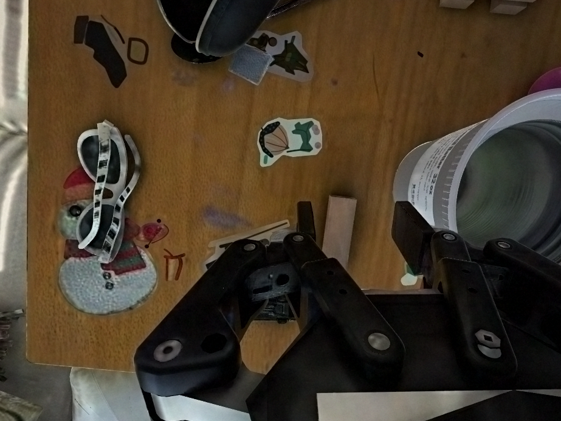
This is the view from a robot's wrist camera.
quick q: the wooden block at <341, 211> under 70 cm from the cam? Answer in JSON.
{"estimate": true}
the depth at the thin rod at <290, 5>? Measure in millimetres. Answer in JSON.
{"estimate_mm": 267}
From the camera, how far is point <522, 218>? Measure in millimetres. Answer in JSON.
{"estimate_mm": 216}
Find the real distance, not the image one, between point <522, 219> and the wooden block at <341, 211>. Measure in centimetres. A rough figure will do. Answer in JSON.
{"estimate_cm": 14}
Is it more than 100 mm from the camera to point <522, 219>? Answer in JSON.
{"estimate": true}
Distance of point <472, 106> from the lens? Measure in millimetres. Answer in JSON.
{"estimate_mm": 282}
